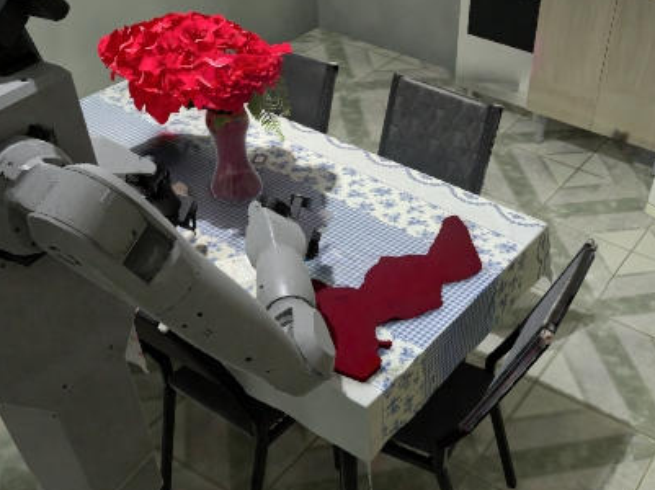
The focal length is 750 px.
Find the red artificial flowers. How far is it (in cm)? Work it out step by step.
Location: (169, 64)
Edges: (190, 109), (203, 14)
Apparent size = sqrt((203 - 190)^2 + (109 - 14)^2) = 96 px
Real size: about 21.7 cm
Distance from the camera = focal length * real size / apparent size = 750 * 21.7 / 96 = 169.5 cm
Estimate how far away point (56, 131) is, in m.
1.03
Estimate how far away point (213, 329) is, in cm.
107.9
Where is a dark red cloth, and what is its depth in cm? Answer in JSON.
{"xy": [412, 296], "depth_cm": 175.1}
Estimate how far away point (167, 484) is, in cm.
224.6
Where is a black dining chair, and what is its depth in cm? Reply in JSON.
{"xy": [433, 420], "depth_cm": 196.9}
